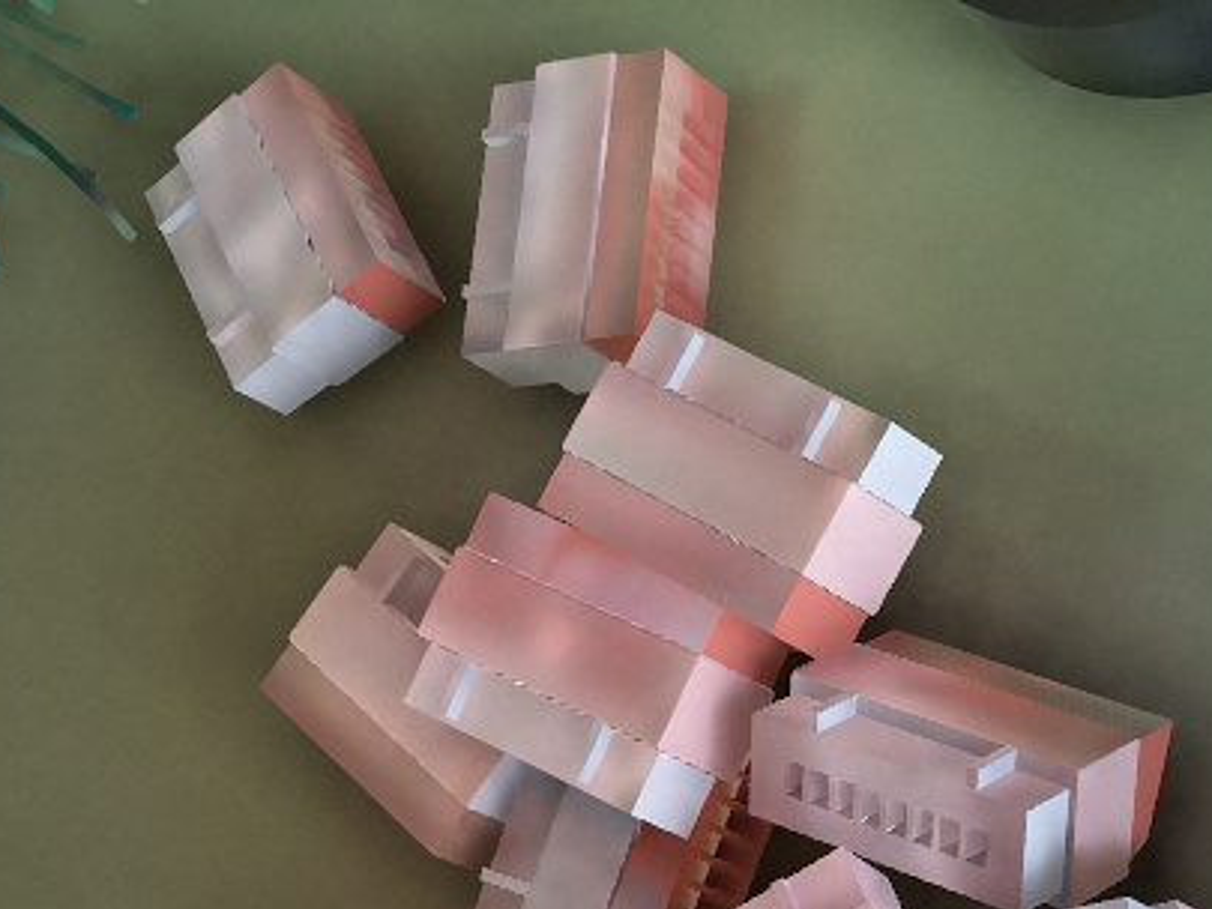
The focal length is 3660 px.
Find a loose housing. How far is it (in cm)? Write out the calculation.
Pixel: (561, 255)
Endpoints: (574, 392), (610, 51)
Size in the image = √((610 − 574)² + (392 − 51)²) = 343 px
True size ≈ 3.4 cm
Distance = focal length × true size ÷ size in the image = 3660 × 3.4 ÷ 343 = 36.3 cm
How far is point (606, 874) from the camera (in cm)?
34.1
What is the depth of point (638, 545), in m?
0.333
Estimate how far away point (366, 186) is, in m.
0.390
